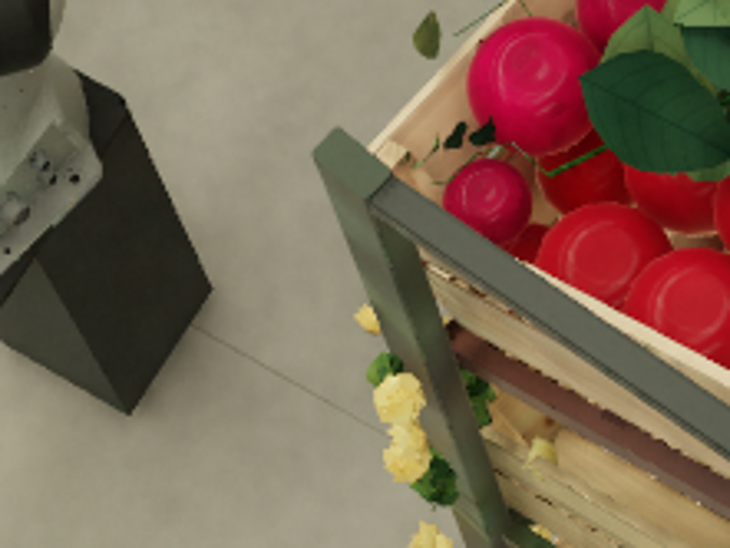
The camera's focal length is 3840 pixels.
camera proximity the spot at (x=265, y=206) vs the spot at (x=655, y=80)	the spot at (x=655, y=80)
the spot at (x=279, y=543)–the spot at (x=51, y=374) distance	27 cm
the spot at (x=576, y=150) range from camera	220 cm
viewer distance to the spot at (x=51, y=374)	348 cm
